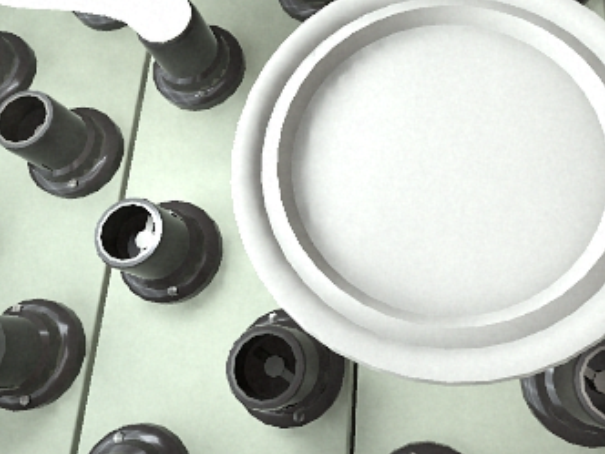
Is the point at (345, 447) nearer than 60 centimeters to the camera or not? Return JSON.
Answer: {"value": true}
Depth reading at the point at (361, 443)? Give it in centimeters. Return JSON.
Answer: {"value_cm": 25.9}
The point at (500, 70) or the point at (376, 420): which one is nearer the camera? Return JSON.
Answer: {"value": "point at (500, 70)"}
